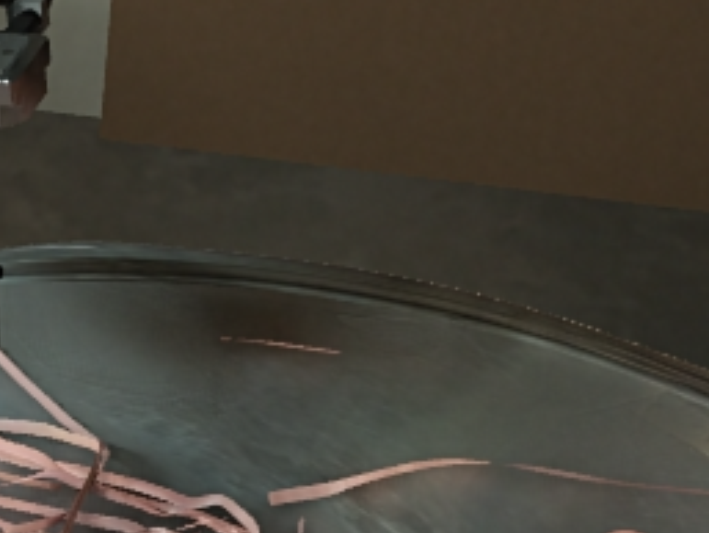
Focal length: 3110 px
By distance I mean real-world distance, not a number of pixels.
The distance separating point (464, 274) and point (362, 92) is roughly 0.23 m.
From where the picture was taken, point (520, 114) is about 3.19 m away.
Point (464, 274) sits 3.11 m from the camera.
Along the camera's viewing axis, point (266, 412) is 1.59 m out.
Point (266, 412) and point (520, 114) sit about 1.64 m from each other.
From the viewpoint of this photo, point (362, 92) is 3.19 m away.
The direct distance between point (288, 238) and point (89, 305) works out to 1.48 m.
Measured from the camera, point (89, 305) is 1.64 m away.
